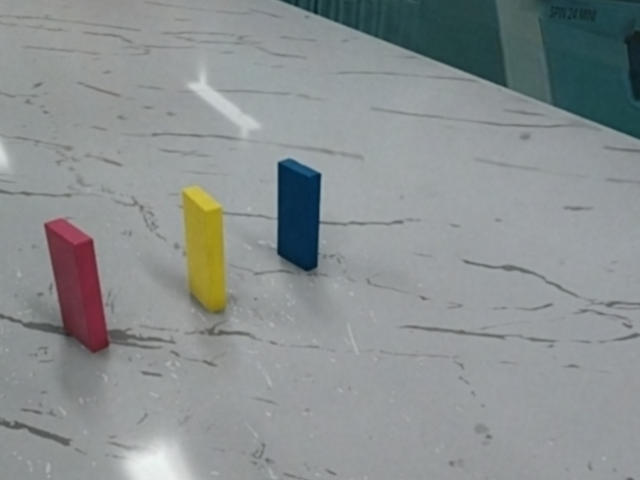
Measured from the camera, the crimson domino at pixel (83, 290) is 23.8 cm away.
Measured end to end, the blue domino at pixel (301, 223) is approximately 4.4 cm.
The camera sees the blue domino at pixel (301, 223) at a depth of 29.7 cm.
